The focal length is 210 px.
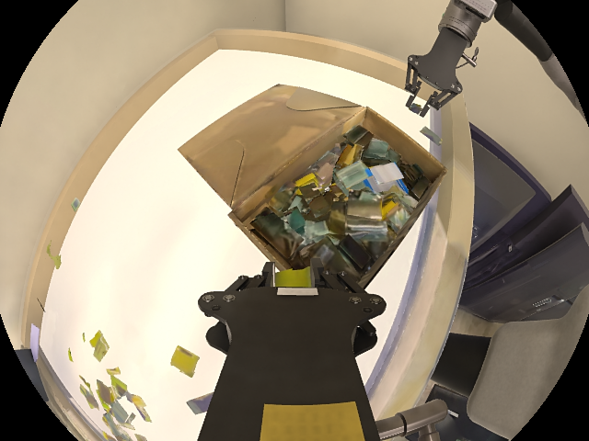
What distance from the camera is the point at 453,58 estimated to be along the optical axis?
0.173 m

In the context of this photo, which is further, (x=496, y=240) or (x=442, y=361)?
(x=496, y=240)

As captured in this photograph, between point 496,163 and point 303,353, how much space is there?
90.6 centimetres

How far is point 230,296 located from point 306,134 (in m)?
0.211

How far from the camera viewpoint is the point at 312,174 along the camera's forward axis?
9.89 inches

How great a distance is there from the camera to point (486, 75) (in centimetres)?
64.0

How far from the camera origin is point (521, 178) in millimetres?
483

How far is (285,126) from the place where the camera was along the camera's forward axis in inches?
10.31

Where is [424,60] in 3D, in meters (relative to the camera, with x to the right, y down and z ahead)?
(0.182, -0.224, 0.197)

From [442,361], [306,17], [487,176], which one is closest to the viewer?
[442,361]

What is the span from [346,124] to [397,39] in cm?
114.8

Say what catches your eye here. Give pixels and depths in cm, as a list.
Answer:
- brown cardboard box (280, 153): 23.4 cm
- yellow plastic chip (187, 359): 21.5 cm

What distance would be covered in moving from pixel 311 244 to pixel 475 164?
0.737 metres

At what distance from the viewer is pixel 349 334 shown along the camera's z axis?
2.72 inches

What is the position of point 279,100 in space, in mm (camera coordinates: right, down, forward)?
(-25, -194, 306)

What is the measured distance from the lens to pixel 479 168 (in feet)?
1.789

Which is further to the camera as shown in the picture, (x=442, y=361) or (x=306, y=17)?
(x=306, y=17)

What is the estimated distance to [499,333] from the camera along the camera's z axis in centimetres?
18.8
